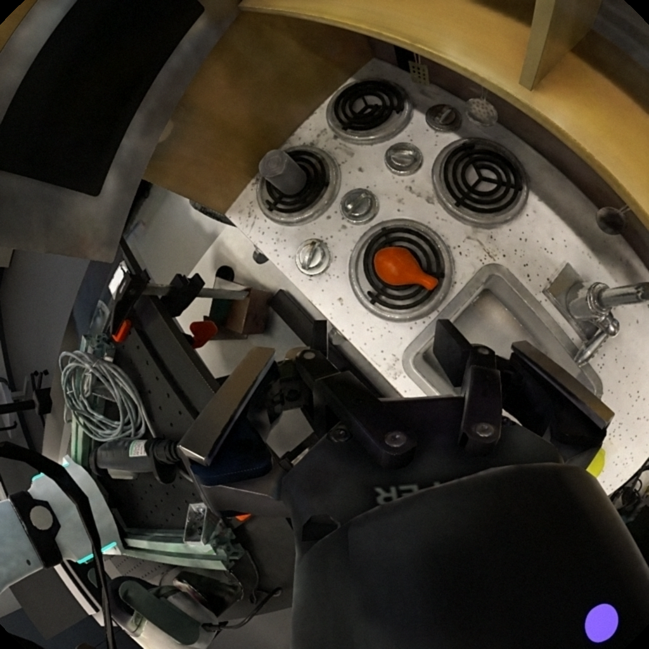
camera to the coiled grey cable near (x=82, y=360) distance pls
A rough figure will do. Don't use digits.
Twenty-eight centimetres
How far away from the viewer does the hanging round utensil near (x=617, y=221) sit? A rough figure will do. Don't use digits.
Twenty-one centimetres
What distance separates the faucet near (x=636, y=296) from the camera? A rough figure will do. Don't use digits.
Sixteen centimetres
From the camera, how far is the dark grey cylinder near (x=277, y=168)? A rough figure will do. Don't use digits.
Thirty-four centimetres
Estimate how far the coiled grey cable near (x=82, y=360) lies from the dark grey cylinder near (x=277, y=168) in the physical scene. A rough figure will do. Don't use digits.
Thirty-four centimetres
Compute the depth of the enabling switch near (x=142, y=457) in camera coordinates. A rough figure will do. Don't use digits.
Twenty-eight centimetres
